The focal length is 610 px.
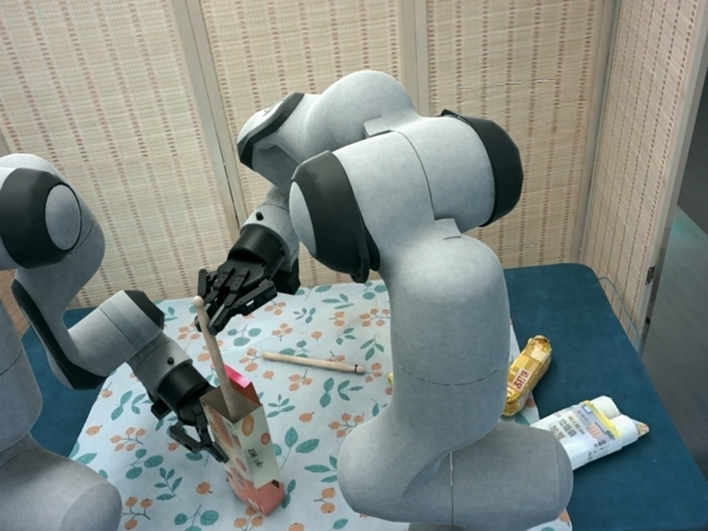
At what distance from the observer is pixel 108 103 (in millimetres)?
1369

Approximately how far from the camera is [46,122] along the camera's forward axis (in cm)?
137.1

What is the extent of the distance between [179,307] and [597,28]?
1.252m

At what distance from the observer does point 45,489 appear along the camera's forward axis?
0.649 metres

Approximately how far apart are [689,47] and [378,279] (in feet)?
3.173

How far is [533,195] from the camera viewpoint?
5.662 feet

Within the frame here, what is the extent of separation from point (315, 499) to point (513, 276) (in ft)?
2.471

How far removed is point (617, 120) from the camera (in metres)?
1.495

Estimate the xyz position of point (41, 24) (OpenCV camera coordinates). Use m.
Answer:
(-0.650, -0.501, 1.261)

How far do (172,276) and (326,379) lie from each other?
1.980ft

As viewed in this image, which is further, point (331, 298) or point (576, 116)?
point (576, 116)

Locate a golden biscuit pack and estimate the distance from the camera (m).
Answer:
(541,359), 1.195 m

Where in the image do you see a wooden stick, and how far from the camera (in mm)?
(231, 398), 907 mm

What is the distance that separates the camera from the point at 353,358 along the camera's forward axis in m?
1.332

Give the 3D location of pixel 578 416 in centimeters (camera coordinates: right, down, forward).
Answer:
(39.9, 26.8, 107.9)

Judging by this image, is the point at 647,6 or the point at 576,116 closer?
the point at 647,6

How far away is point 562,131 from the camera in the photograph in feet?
5.340

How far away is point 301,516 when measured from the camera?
1028 millimetres

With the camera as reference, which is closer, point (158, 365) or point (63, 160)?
point (158, 365)
